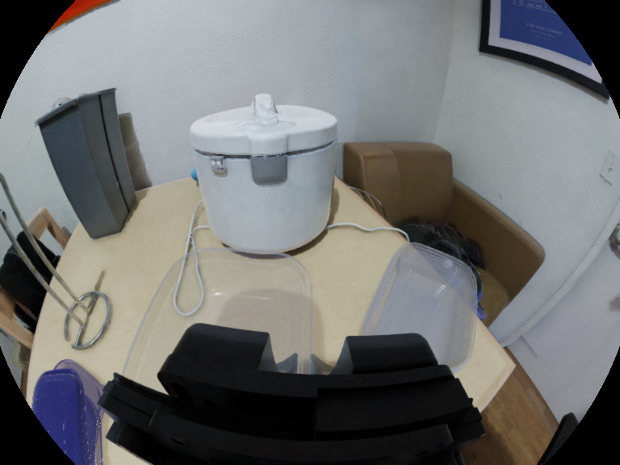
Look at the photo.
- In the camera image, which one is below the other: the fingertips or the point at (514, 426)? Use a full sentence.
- The point at (514, 426) appears below the fingertips in the camera image.
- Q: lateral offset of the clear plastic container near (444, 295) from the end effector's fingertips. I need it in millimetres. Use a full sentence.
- In the left-right direction, the clear plastic container near (444, 295) is displaced from the claw by 228 mm to the right.
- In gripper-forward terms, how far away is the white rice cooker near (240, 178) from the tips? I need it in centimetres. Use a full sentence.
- The gripper's remaining advance to be level with the white rice cooker near (240, 178) is 20.3 cm.
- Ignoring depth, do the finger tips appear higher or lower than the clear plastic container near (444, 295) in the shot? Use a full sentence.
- The finger tips are lower in the shot.
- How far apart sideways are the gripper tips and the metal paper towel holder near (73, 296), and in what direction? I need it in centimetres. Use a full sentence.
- For the fingers to line up with the metal paper towel holder near (73, 296), the hand should shift 41.3 cm to the left.
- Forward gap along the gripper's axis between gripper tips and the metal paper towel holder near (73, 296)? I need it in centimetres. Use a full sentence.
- Along the gripper's pointing direction, the metal paper towel holder near (73, 296) lies ahead of the fingertips by 7.1 cm.
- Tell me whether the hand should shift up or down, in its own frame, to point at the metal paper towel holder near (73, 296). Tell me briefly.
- Move the gripper down.
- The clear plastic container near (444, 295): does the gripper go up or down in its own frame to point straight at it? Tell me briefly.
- Go down.
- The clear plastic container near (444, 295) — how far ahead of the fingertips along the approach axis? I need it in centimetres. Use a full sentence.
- Depth-wise, along the approach, the clear plastic container near (444, 295) lies in front of the fingers by 17.2 cm.
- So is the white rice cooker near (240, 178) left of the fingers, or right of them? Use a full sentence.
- For alignment with the white rice cooker near (240, 178), the direction of travel is left.
